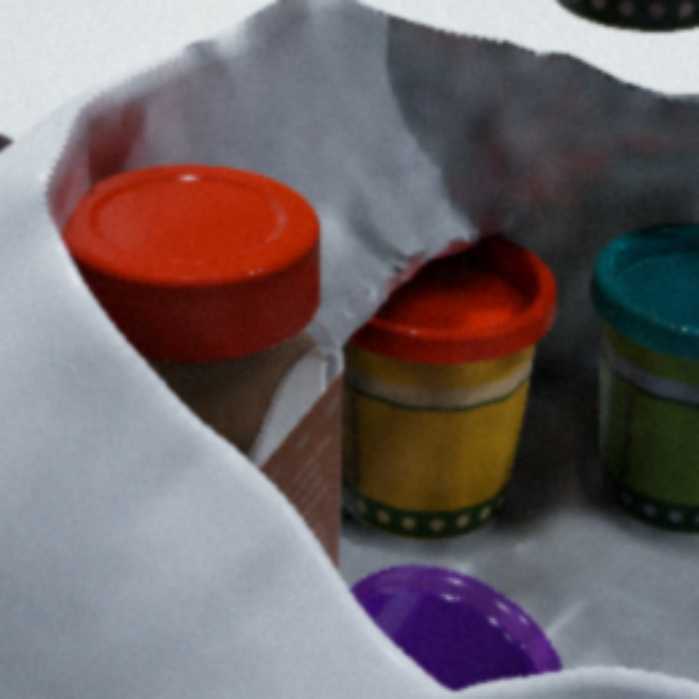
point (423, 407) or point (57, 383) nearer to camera point (57, 383)
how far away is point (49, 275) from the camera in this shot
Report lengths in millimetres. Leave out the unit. 307
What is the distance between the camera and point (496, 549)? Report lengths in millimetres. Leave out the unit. 421
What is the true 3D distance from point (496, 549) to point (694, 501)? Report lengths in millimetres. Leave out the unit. 46
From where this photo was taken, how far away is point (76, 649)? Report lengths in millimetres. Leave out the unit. 304
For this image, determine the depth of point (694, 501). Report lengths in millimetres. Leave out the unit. 430
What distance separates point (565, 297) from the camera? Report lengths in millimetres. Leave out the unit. 463
